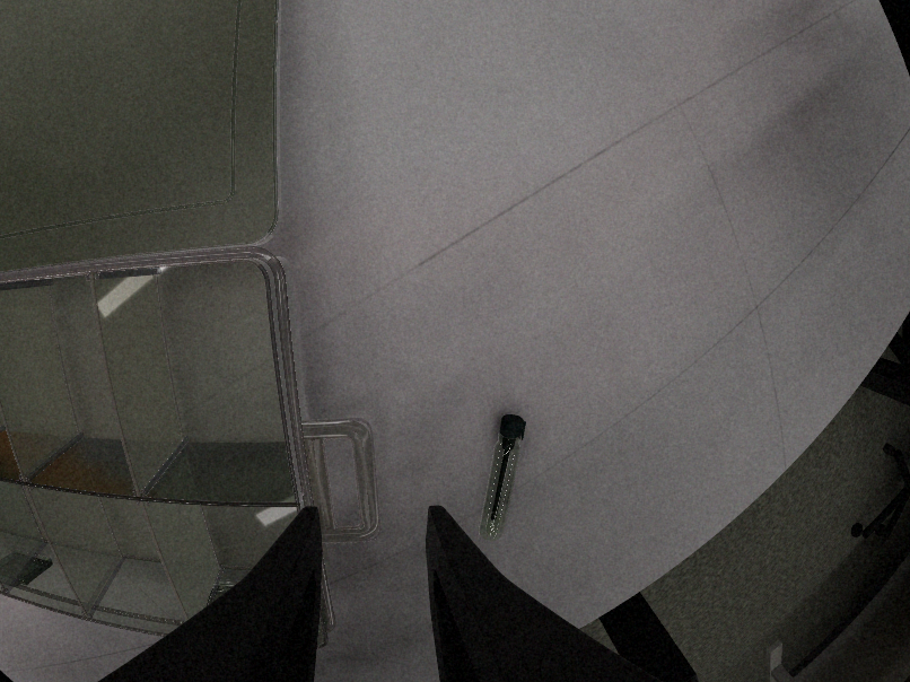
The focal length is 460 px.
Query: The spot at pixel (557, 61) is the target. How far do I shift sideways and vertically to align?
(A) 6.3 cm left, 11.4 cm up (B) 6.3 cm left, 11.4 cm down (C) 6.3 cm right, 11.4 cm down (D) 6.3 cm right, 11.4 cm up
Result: (D)
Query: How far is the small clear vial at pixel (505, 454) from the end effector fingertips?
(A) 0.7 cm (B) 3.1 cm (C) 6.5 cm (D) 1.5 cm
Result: (C)
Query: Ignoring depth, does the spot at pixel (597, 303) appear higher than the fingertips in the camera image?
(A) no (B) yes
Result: (B)
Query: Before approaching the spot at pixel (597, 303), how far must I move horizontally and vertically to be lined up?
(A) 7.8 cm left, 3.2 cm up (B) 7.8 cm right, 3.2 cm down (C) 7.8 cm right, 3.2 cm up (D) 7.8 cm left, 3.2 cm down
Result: (C)
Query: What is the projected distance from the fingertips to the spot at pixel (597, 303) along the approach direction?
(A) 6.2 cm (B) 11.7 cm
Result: (A)
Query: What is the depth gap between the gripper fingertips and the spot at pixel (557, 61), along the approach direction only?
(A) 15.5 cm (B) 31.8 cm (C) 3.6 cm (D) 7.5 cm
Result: (D)
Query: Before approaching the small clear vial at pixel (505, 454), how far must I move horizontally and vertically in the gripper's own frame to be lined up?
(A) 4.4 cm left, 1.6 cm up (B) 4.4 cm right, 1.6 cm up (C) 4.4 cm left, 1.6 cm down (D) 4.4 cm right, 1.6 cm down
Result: (D)
